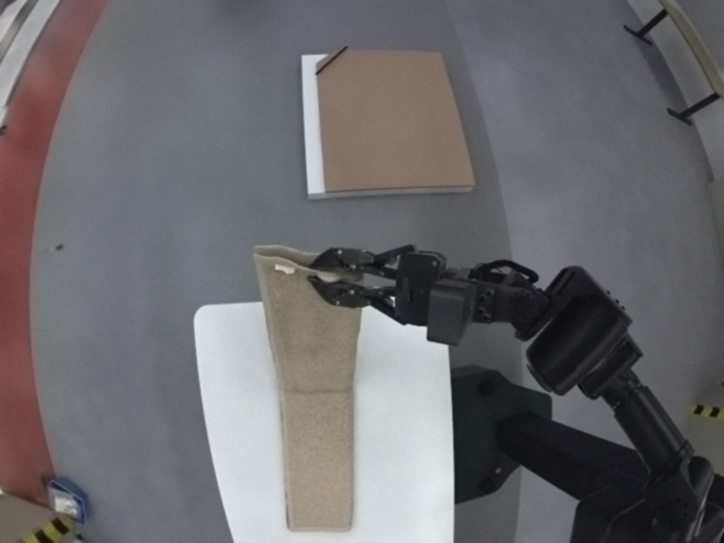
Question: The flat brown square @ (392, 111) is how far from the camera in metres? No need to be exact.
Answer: about 1.6 m

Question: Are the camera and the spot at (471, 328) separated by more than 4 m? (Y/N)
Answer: N

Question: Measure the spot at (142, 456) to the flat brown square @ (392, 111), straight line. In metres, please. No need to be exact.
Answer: about 2.3 m

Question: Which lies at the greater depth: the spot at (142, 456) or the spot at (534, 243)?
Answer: the spot at (534, 243)

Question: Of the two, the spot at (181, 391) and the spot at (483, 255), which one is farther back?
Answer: the spot at (483, 255)

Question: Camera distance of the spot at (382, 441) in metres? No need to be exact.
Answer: about 0.7 m

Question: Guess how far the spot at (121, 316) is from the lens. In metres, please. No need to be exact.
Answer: about 1.4 m

